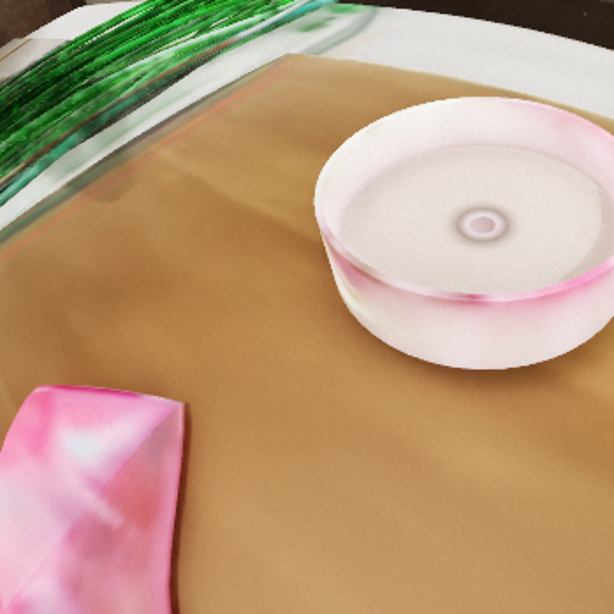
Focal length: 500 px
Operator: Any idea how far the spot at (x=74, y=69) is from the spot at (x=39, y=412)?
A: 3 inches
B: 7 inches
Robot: B: 7 inches
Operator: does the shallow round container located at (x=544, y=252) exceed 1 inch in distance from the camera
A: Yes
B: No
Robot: A: Yes
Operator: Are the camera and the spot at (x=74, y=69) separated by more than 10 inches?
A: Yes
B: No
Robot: B: No
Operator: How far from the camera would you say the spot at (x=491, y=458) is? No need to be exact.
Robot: 2 inches
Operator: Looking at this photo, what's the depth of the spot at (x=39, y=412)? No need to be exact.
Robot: 3 inches
